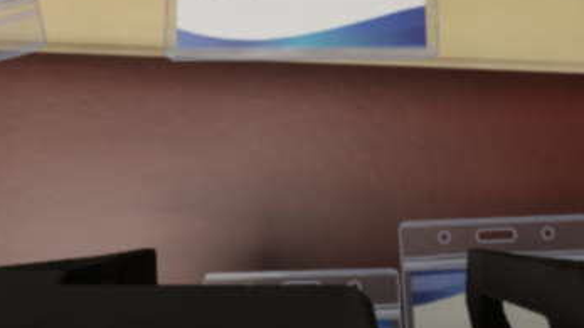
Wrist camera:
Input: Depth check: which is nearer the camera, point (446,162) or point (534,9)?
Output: point (534,9)
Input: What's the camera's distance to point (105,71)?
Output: 31.7 cm
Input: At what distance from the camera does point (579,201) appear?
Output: 31.3 cm
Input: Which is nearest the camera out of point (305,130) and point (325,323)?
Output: point (325,323)
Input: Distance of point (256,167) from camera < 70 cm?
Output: yep
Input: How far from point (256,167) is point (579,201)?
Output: 12.0 cm
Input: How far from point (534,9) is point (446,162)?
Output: 10.6 cm
